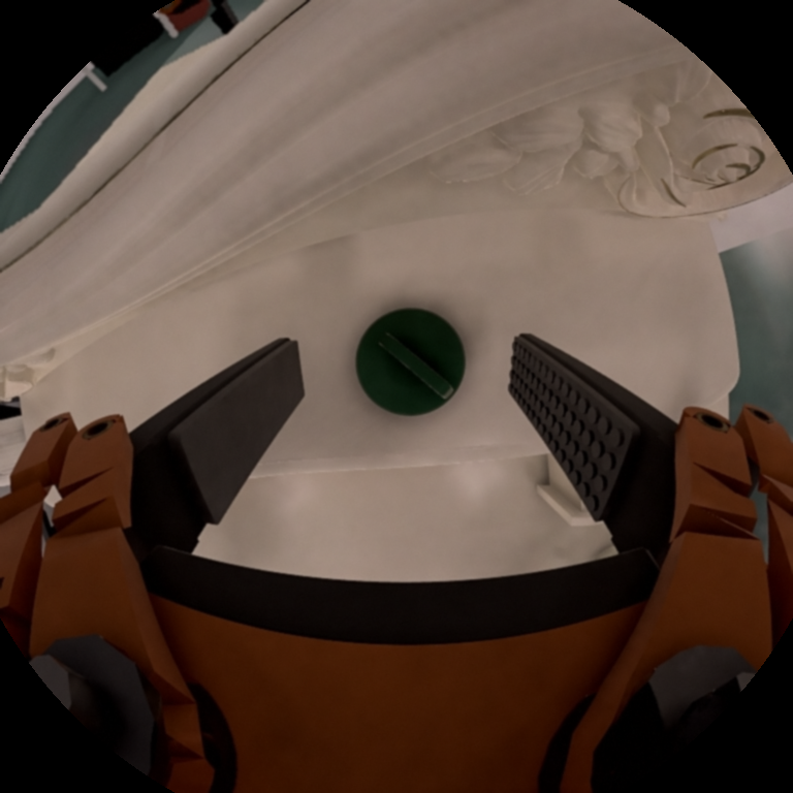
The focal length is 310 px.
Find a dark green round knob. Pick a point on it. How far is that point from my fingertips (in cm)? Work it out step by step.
Where the fingertips would meet: at (405, 356), depth ≈ 11.1 cm
Dark green round knob: at (393, 371), depth ≈ 14.7 cm
Forward = object depth - fingertip depth = 14.7 - 11.1 = 3.6 cm
Right of the fingertips ≈ -0.4 cm
Down from the fingertips ≈ 0.2 cm
Distance = √(forward² + right² + down²) = √(3.6² + (-0.4)² + 0.2²) = 3.6 cm
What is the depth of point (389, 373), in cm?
14.8
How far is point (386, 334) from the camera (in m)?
0.147
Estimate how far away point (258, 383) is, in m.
0.071
